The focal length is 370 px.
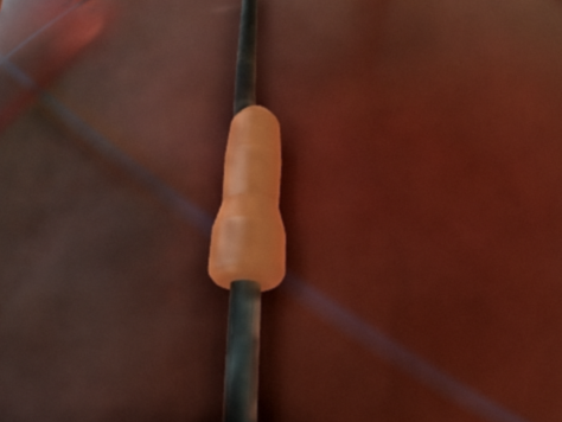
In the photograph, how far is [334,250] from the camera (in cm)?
8.2

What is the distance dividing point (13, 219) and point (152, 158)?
1.70 inches

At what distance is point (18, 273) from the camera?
7.5 cm

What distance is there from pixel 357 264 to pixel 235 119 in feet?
0.144

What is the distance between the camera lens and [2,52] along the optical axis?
4.49 inches

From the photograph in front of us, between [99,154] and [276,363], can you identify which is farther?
[99,154]

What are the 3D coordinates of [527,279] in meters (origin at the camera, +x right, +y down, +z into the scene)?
(0.063, 0.018, 0.079)

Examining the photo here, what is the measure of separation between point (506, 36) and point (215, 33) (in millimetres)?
122

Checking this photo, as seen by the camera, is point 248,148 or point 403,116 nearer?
point 248,148

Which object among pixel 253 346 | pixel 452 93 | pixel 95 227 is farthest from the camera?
pixel 452 93

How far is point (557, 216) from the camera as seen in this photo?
88mm

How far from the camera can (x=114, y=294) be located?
0.247 ft

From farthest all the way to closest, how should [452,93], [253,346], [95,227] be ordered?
[452,93] → [95,227] → [253,346]

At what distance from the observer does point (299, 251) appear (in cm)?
8.2

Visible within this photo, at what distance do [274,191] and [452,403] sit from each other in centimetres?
6.1

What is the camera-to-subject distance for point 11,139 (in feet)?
0.307

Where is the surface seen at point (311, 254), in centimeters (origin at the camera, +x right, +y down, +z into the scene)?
(0.7, 1.0, 8.1)

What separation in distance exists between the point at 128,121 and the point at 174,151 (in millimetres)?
19

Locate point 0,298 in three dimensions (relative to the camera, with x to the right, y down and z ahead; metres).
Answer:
(-0.070, 0.023, 0.072)

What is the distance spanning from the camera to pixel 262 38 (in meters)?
0.114

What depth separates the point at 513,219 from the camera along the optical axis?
87 mm

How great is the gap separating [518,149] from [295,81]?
7.3cm

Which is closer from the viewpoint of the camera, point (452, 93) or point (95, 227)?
point (95, 227)
